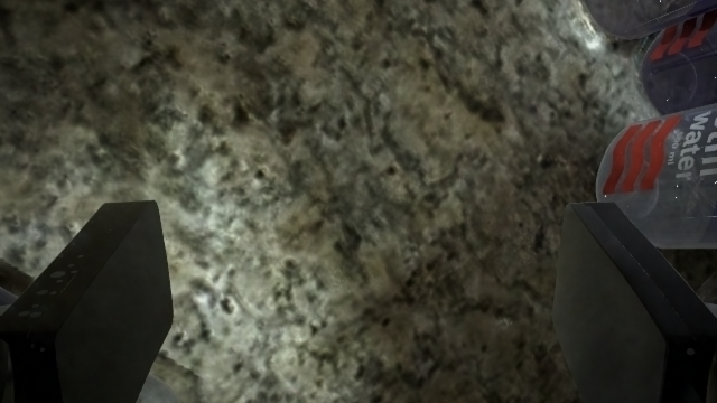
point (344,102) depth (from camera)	32.5 cm.
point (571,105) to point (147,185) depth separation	8.6 cm.
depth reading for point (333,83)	32.3 cm.
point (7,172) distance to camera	27.0 cm.
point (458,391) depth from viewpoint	33.7 cm.
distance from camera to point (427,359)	33.2 cm.
